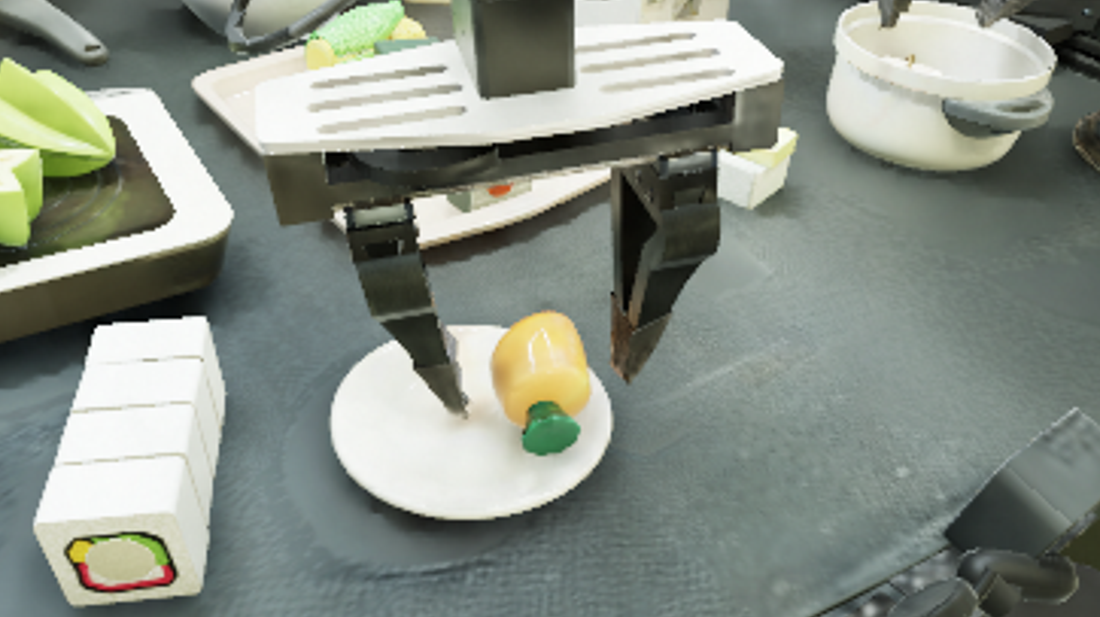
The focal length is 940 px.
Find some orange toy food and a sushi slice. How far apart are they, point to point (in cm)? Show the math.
Orange toy food: pixel (539, 399), depth ≈ 32.4 cm
Sushi slice: pixel (83, 439), depth ≈ 28.0 cm
Offset across the image ≈ 13.5 cm
Depth offset = 32.4 - 28.0 = 4.4 cm
Straight-line distance = √(offset across the image² + depth offset²) = √(13.5² + 4.4²) = 14.2 cm
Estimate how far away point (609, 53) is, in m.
0.286
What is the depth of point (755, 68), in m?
0.274
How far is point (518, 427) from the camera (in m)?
0.344
